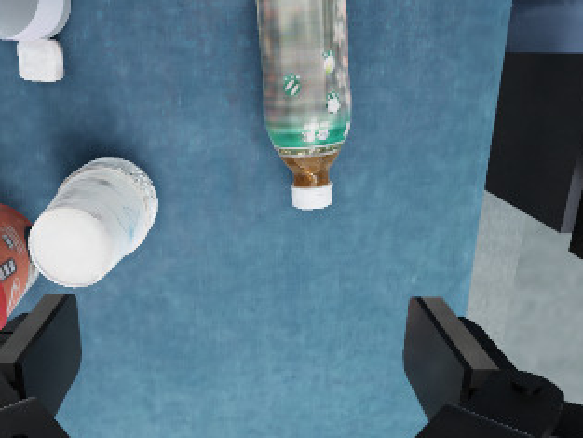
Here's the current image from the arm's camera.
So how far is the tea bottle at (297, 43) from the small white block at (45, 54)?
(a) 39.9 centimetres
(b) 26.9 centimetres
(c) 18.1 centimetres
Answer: (c)
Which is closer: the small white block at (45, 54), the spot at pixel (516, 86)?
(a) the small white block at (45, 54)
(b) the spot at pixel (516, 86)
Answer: (a)
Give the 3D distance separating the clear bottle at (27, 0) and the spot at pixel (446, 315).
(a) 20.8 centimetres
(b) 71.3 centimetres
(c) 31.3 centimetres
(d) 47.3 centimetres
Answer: (c)
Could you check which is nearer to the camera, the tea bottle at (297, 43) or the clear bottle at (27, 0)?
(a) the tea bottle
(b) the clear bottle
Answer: (b)
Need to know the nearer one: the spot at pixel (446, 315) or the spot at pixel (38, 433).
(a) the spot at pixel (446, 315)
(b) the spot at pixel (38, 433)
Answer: (b)
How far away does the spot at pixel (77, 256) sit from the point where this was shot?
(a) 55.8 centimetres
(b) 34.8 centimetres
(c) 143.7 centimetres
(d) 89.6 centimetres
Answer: (b)
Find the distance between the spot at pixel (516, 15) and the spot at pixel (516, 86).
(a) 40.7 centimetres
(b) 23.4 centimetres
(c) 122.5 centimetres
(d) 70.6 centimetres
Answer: (b)
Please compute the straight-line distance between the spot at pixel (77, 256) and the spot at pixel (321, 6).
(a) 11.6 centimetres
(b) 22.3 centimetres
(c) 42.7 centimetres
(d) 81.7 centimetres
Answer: (b)
